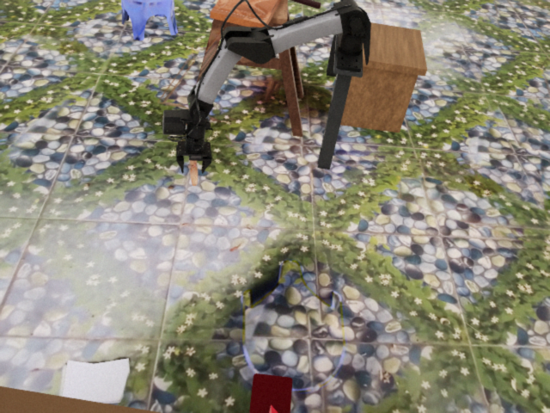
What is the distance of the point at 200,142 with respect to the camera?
166.3cm

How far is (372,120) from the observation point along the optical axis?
2.016m

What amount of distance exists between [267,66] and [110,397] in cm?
113.6

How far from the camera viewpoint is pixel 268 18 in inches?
65.14

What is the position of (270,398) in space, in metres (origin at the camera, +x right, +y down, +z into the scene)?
(-0.007, 0.277, 0.788)

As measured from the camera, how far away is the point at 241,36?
151.0 centimetres

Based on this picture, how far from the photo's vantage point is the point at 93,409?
0.728 meters

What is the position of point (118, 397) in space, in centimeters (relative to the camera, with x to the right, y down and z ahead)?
(-34.5, 42.1, 120.1)

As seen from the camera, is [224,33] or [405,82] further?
[405,82]

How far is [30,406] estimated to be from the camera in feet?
2.370

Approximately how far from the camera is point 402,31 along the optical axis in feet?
6.662

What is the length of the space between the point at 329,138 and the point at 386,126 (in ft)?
1.194

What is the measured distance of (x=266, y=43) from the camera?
1.452 metres

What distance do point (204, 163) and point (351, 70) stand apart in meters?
0.544

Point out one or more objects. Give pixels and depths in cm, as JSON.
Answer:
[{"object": "blue plastic stool", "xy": [138, 14], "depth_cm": 227.8}]

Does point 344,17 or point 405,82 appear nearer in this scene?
point 344,17

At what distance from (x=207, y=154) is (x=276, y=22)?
0.469 metres
